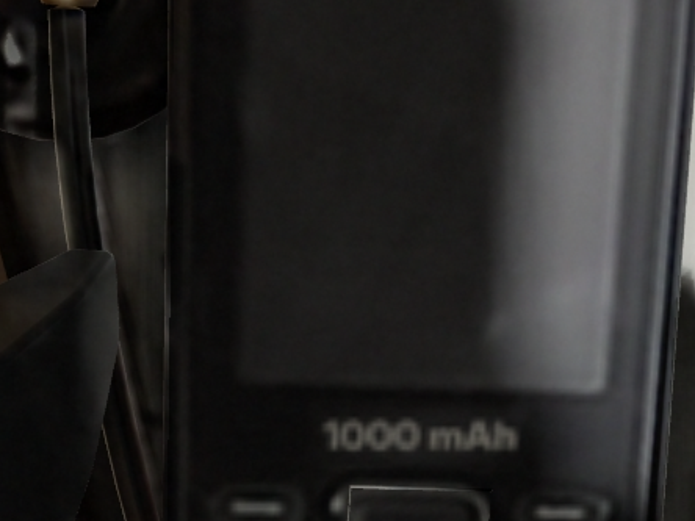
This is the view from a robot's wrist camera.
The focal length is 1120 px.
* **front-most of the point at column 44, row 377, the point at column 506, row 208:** point at column 44, row 377
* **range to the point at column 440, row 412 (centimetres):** 11.6
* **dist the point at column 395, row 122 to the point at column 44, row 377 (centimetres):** 4.4
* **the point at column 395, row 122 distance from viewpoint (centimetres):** 11.2
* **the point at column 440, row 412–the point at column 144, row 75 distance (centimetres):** 4.7
